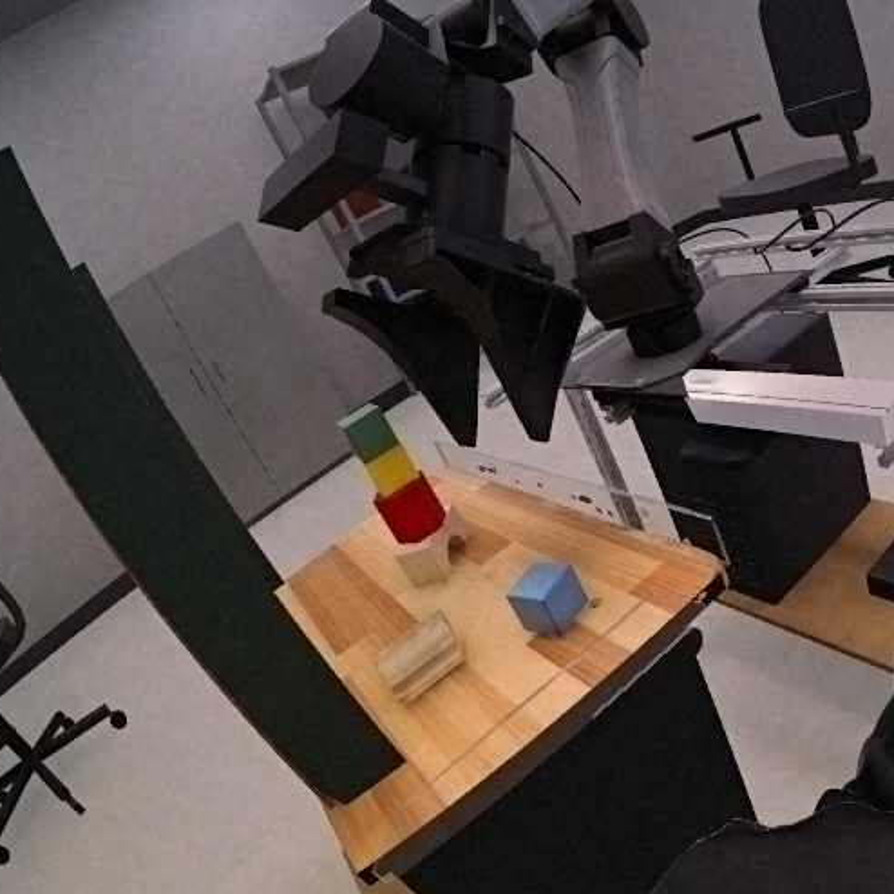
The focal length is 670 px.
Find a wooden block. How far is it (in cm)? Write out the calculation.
Location: (409, 659)
Edges: (387, 683), (454, 631)
Size in pixels = sqrt((454 - 387)^2 + (683 - 631)^2) = 85 px
True size ≈ 4.9 cm
Depth = focal length * true size / size in pixels = 670 * 4.9 / 85 = 38.6 cm
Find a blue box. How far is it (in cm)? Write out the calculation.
Location: (543, 590)
Edges: (523, 627), (573, 568)
Size in pixels = sqrt((573 - 523)^2 + (627 - 568)^2) = 77 px
True size ≈ 4.5 cm
Depth = focal length * true size / size in pixels = 670 * 4.5 / 77 = 39.2 cm
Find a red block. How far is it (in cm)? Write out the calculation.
Location: (409, 522)
Edges: (386, 524), (435, 495)
Size in pixels = sqrt((435 - 386)^2 + (524 - 495)^2) = 57 px
True size ≈ 4.2 cm
Depth = focal length * true size / size in pixels = 670 * 4.2 / 57 = 49.4 cm
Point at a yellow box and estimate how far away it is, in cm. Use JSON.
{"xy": [382, 475], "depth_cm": 45.8}
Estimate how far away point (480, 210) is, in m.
0.323
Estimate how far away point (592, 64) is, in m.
0.488
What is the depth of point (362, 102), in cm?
27.5
